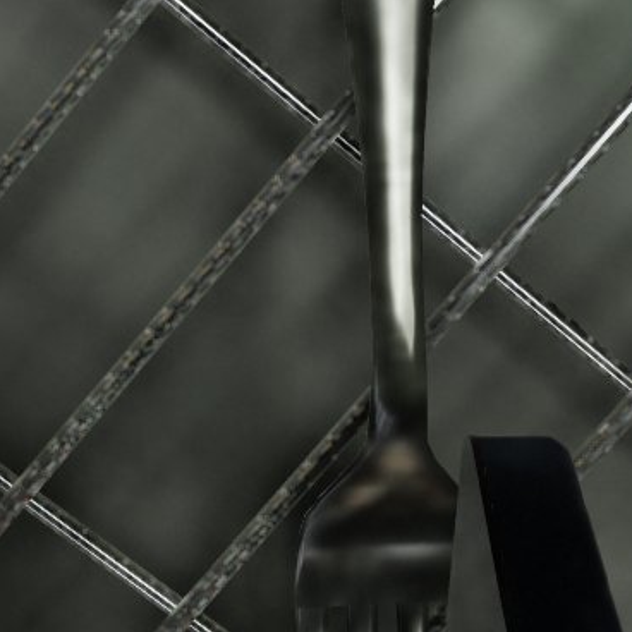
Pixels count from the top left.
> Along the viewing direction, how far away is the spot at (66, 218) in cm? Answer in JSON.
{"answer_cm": 18.6}
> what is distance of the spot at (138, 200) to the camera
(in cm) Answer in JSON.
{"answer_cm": 18.6}
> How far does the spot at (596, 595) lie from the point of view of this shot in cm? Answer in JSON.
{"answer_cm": 7.6}
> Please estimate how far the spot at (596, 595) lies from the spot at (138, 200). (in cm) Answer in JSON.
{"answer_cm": 12.2}
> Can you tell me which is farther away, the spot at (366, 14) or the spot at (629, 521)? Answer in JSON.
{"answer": "spot at (629, 521)"}
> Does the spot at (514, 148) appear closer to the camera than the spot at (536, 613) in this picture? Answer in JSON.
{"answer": false}
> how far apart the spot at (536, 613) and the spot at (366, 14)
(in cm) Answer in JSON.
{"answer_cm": 8.9}
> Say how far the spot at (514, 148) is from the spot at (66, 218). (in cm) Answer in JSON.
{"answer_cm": 6.4}
